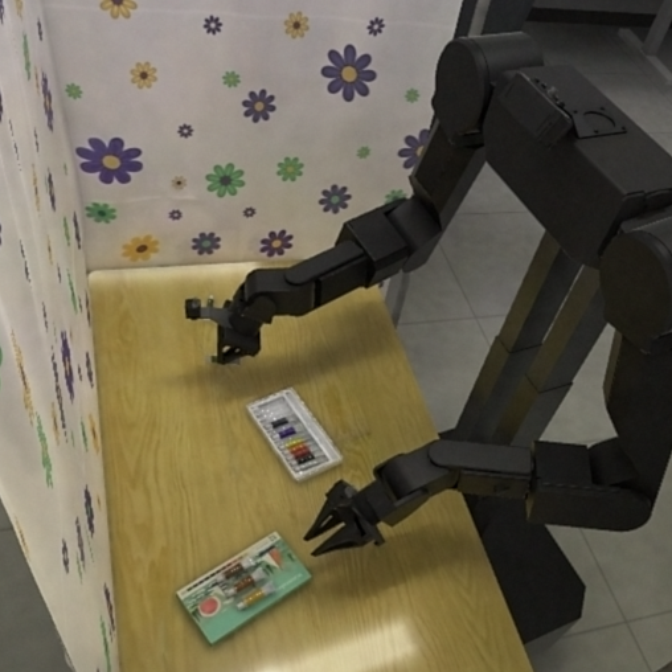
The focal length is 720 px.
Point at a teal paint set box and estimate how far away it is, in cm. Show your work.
Location: (200, 597)
Edges: (192, 620), (292, 553)
Size in pixels = sqrt((292 - 192)**2 + (620 - 553)**2) = 120 px
Real size ~ 18.3 cm
Depth = focal length * real size / size in pixels = 720 * 18.3 / 120 = 109.8 cm
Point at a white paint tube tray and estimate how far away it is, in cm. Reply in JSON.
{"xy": [257, 409], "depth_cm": 132.5}
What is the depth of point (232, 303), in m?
1.217
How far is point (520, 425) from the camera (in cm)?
128.2
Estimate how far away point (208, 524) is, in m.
1.179
